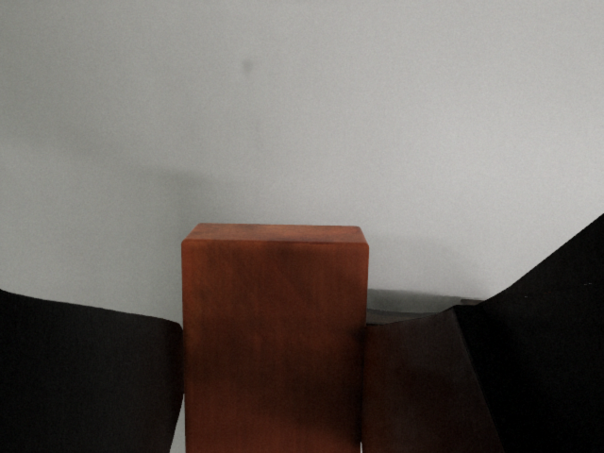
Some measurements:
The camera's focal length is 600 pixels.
**Tell me how far into the scene the spot at pixel (487, 187) sits, measured from the camera. I need it in inches. Roughly is fine.**
6 inches

**What distance is the spot at pixel (468, 45) from the camera at? I need it in inches. Roughly is fine.**
6 inches

**the depth at the spot at pixel (465, 254)? I need it in inches. Roughly is fine.**
6 inches

**Is the camera closer to the spot at pixel (411, 187) than to the spot at pixel (131, 339)? (Y/N)**
N

**Estimate depth: the spot at pixel (377, 310). I need it in inches. Roughly is fine.**
6 inches

**what depth is the spot at pixel (567, 10) at
I need it in inches. Roughly is fine.**
6 inches

**Tell me the distance between the spot at pixel (377, 310) and the spot at pixel (487, 187). I need it in inches. Roughly is fine.**
2 inches

